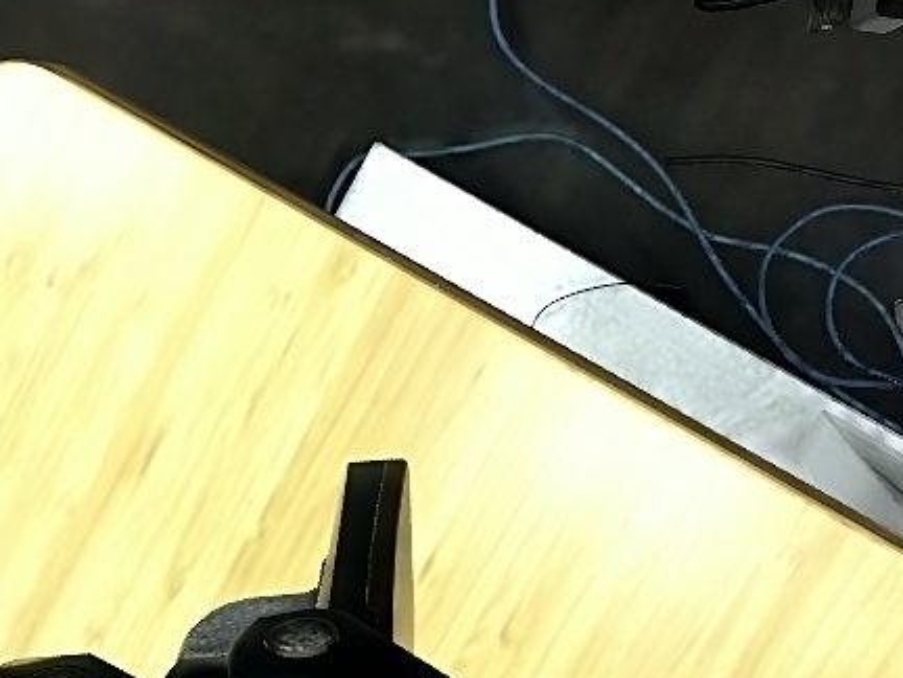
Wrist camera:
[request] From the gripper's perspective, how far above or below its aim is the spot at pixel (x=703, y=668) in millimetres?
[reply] down 159
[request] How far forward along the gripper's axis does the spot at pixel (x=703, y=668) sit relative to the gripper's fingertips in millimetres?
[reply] 215
